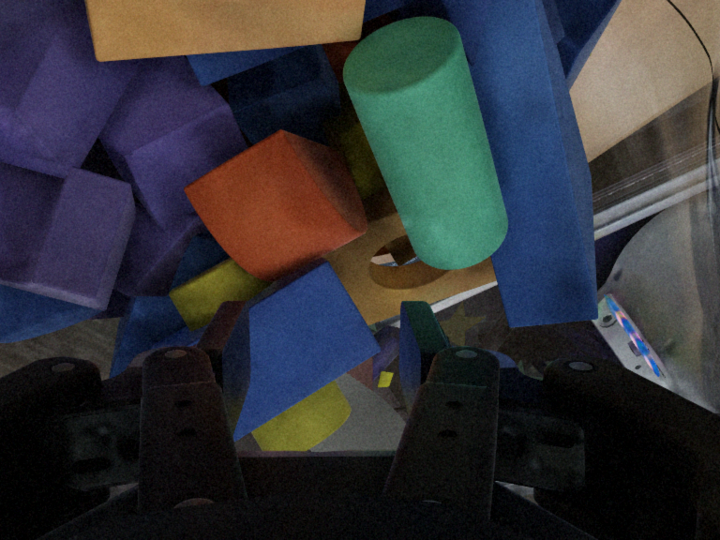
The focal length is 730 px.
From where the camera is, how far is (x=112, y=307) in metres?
0.296

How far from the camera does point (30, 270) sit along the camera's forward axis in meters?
0.217

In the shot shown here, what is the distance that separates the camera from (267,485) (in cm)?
9.3

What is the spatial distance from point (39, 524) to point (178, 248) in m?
0.153

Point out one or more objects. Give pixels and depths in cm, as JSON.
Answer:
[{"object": "small green cylinder", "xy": [445, 223], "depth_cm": 23.3}]

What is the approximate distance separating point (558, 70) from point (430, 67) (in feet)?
0.275

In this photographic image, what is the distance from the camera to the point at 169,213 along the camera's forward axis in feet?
0.830

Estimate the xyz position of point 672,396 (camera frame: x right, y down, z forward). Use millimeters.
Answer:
(49, 20, 115)

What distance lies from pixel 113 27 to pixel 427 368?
0.122 metres

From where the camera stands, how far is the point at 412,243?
0.826ft

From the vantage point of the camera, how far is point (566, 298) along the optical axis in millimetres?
279

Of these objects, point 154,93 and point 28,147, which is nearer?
point 28,147

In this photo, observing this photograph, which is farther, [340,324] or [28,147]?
[340,324]

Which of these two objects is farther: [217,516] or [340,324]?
[340,324]

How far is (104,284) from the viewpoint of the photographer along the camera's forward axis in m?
0.223

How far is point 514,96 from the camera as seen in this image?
24.8cm

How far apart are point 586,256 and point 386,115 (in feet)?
0.355

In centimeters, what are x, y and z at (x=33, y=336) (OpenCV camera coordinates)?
(-12.1, 2.4, 26.6)
